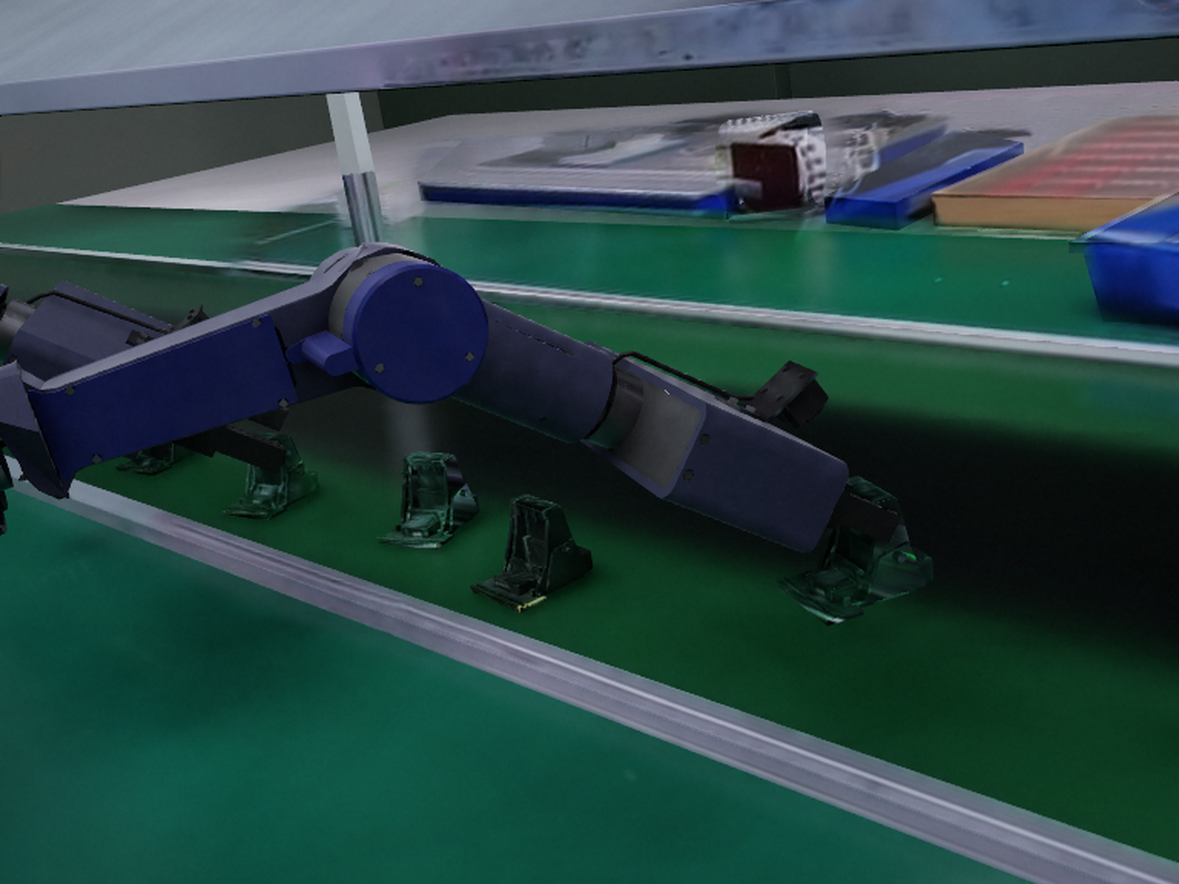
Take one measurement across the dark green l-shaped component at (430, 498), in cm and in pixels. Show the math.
Actual span ≈ 7.3 cm
Endpoints: (424, 547), (436, 453)
Span in pixels = √((436 - 424)² + (547 - 453)²) = 95 px
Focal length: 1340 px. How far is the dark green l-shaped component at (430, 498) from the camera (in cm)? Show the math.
Depth = focal length × actual span / span in pixels = 1340 × 7.3 / 95 = 103.0 cm
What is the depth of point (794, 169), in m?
1.951
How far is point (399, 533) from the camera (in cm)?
101.3
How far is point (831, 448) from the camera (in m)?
1.068
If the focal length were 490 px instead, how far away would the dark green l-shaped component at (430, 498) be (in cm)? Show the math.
Depth = focal length × actual span / span in pixels = 490 × 7.3 / 95 = 37.7 cm
